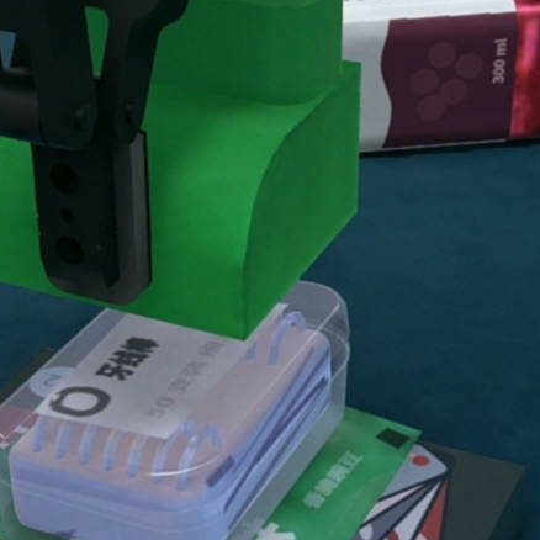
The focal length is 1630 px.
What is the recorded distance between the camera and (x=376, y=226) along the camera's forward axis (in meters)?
0.573

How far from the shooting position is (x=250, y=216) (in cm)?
32.2

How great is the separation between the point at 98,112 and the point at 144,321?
0.346ft

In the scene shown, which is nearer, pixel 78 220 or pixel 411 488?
pixel 78 220

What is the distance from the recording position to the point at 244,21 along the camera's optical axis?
33.7 cm

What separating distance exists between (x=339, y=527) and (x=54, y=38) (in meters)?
0.164

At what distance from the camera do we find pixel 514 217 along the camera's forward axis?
579mm

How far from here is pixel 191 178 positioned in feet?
1.076

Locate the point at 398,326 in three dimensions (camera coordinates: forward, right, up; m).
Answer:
(0.514, 0.041, -0.018)

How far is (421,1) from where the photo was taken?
603 mm

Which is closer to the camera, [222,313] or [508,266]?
[222,313]

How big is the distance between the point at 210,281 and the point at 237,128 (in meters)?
0.032

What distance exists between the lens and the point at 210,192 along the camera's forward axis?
0.326m

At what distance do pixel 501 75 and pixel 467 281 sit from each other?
0.107 metres

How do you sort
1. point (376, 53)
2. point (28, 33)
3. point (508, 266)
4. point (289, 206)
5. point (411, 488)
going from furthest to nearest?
point (376, 53)
point (508, 266)
point (411, 488)
point (289, 206)
point (28, 33)

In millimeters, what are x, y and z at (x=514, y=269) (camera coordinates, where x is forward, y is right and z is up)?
(546, 82, 0)

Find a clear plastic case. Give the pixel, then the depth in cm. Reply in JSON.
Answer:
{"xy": [181, 449], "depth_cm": 35.1}

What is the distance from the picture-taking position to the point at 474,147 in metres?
0.630
